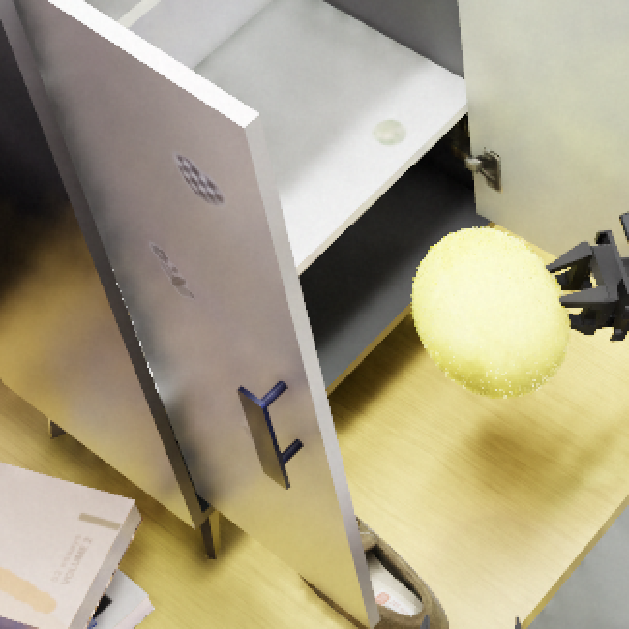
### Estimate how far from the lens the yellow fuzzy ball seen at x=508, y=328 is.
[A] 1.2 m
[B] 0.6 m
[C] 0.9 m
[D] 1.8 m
D

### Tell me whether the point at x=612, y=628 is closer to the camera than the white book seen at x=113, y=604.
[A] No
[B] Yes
A

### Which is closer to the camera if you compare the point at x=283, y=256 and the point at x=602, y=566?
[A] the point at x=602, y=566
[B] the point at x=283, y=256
B

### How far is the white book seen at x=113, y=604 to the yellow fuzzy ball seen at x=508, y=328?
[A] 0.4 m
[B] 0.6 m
B

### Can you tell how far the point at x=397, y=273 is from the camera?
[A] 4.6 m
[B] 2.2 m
B

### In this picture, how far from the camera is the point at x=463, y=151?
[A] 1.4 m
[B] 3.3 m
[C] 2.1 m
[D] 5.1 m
C

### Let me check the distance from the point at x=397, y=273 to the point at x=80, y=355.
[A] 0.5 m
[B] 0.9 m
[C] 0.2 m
A

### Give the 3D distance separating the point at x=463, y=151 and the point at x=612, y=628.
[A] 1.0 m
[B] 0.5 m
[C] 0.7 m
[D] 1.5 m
A

